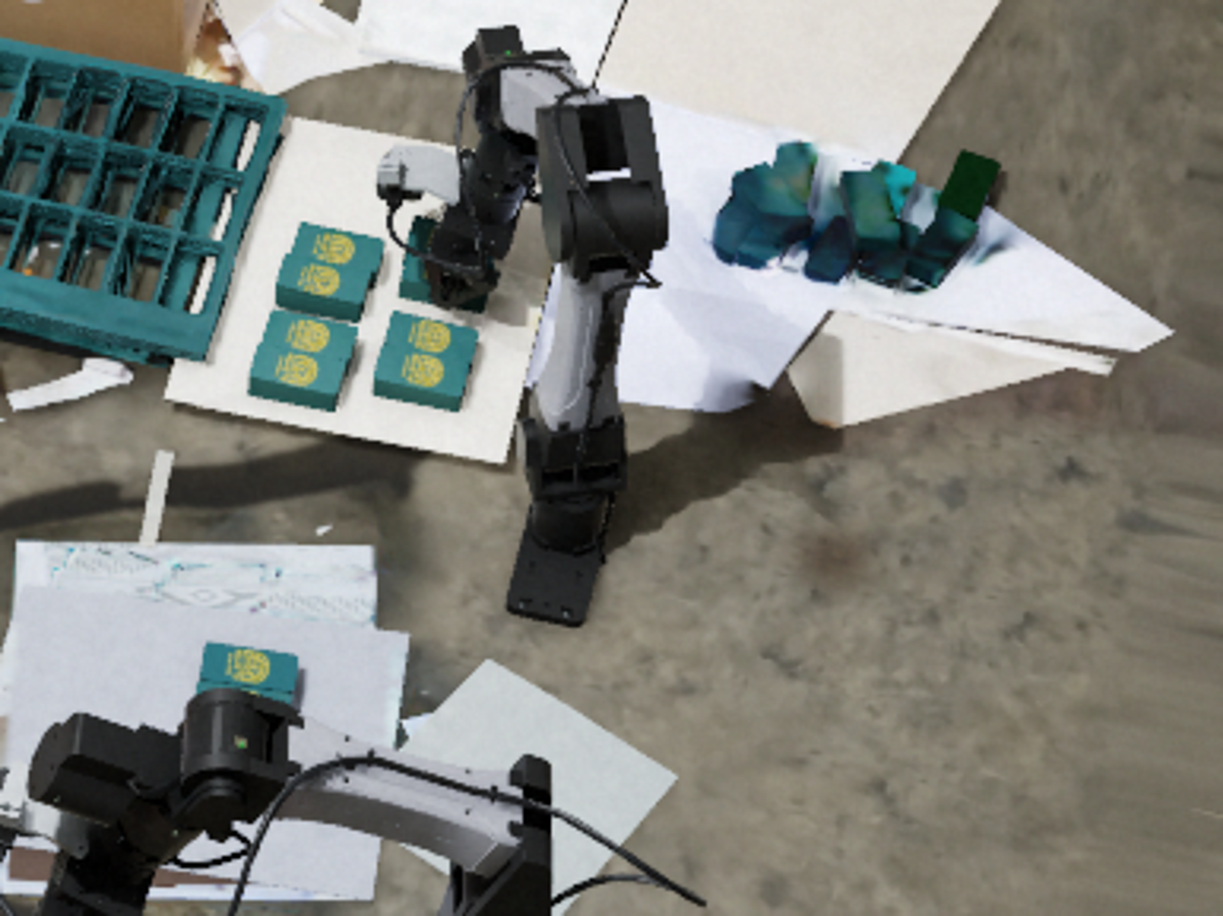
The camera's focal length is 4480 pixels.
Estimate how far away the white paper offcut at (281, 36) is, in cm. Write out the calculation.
True size ≈ 12.4 cm
Opposite edges: (234, 42), (363, 27)
Apparent size = sqrt((363 - 234)^2 + (42 - 27)^2) = 130 px
Depth = focal length * true size / apparent size = 4480 * 12.4 / 130 = 427.3 cm
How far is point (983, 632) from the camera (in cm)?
386.8
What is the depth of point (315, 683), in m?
3.741
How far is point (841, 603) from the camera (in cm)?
386.9
